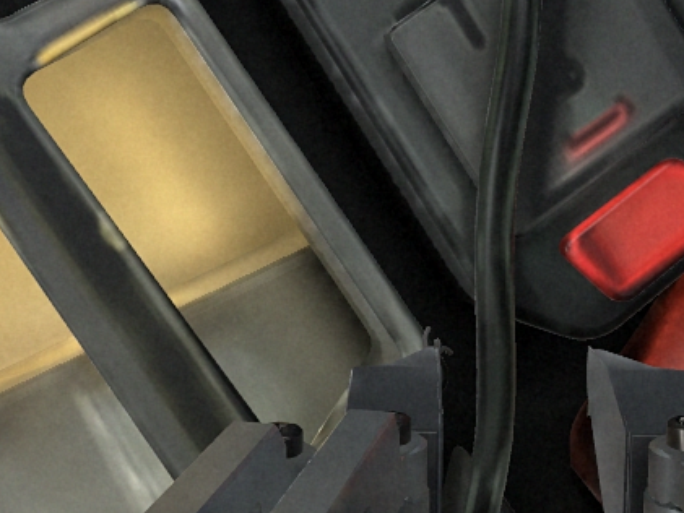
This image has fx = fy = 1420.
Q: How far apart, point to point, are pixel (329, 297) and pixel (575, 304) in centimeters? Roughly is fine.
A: About 6 centimeters.
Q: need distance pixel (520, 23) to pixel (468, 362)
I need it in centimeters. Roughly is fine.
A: About 9 centimeters.
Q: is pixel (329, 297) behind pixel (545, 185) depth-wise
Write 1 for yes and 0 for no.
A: 1
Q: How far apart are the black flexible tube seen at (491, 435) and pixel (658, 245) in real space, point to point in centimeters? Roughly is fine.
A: About 5 centimeters.
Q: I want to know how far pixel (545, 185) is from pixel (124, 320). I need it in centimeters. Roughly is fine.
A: About 9 centimeters.
